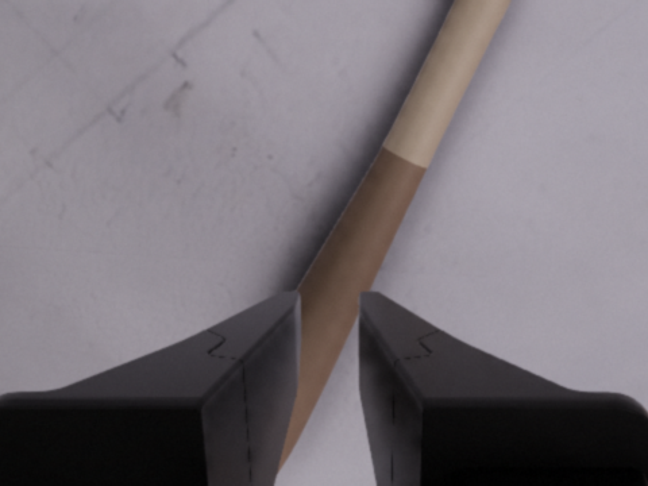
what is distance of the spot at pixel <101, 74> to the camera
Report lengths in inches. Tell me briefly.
That's 10.4 inches.
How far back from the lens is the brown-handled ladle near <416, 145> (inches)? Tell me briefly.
10.3 inches, roughly.
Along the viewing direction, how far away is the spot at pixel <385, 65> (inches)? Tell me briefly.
I'd say 10.7 inches.
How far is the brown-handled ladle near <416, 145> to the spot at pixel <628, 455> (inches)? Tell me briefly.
The distance is about 6.2 inches.
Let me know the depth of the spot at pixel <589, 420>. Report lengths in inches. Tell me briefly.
4.4 inches or so.
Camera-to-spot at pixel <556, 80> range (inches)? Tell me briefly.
10.9 inches.
